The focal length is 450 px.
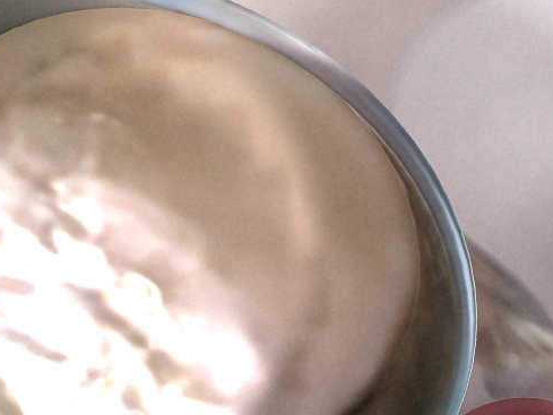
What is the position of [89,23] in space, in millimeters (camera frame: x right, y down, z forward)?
(-81, -80, 202)

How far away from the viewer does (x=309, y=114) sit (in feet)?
0.69

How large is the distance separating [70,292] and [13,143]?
0.262ft

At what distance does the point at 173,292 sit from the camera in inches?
9.29

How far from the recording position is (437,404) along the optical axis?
0.688 ft

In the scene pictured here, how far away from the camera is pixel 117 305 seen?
24.0cm

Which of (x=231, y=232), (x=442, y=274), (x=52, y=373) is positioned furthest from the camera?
(x=52, y=373)

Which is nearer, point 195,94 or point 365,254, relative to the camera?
point 195,94

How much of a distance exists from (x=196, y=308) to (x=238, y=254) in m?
0.04

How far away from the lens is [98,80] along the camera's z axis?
20.9 cm

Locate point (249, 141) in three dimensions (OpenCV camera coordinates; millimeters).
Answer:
(-13, -31, 213)

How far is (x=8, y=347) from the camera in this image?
251mm

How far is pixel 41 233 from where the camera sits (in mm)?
233

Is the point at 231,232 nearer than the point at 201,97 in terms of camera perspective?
No

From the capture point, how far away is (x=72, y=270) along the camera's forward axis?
0.779 ft

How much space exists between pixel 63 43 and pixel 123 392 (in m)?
0.19

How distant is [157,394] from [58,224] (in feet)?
0.36

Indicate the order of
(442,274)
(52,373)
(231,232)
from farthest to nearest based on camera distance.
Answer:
(52,373)
(231,232)
(442,274)

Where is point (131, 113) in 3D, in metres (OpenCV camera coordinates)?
(-0.066, -0.043, 0.212)

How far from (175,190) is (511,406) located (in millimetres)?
657

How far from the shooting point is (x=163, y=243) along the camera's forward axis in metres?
0.23

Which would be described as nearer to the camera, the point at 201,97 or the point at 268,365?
the point at 201,97

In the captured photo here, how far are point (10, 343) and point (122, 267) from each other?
3.15 inches
